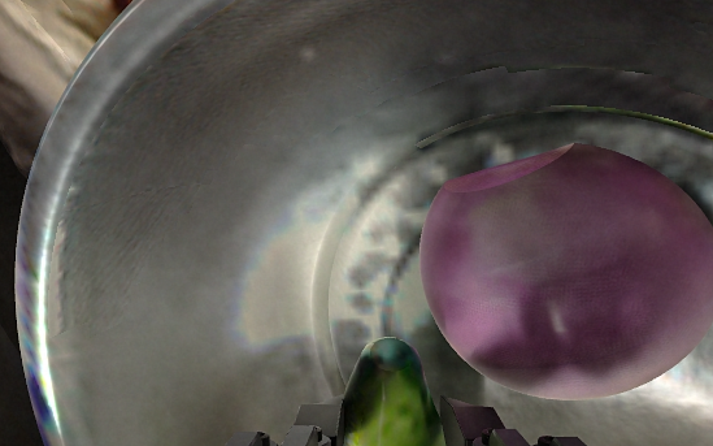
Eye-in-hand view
The spot at (155, 401) and the peeled red onion seen at (555, 282) differ in depth, and the closer of them is the peeled red onion seen at (555, 282).
The spot at (224, 203) lies at roughly 228 mm from the camera.
The picture puts the spot at (42, 425) at a depth of 224 mm.
The distance from the camera to the spot at (301, 172) comes out to 232 mm.
